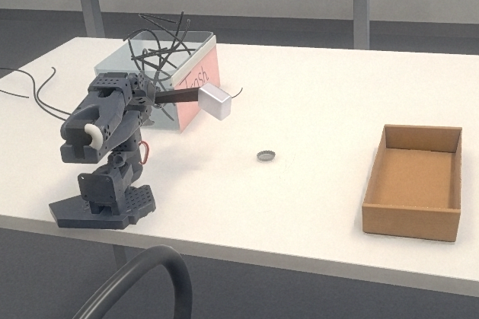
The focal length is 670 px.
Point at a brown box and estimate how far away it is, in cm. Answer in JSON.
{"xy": [407, 154], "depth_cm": 107.1}
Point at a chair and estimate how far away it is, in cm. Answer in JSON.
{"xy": [129, 273], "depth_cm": 76.8}
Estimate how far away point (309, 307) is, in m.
1.883
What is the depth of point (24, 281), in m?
2.065
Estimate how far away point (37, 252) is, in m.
2.201
